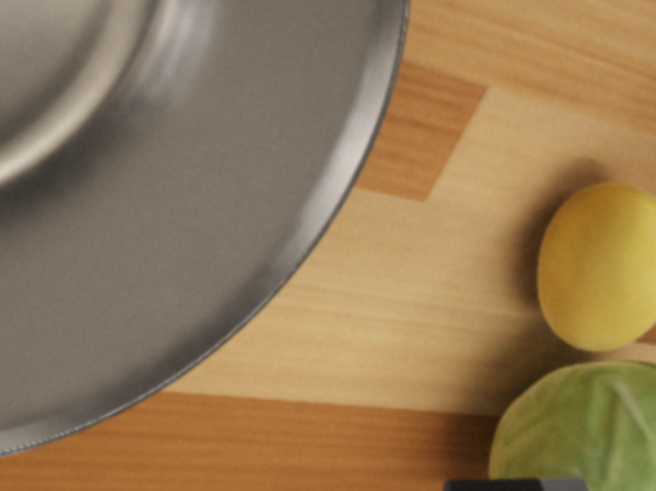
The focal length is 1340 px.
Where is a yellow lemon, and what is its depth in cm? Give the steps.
Location: (638, 247)
Edges: (609, 182), (609, 350)
Apparent size = 350 - 182 = 168 px
Actual size: about 4.2 cm
Depth = focal length * actual size / apparent size = 1340 * 4.2 / 168 = 33.5 cm
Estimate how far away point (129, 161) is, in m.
0.25
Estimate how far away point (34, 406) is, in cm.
22.1
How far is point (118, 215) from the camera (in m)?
0.24
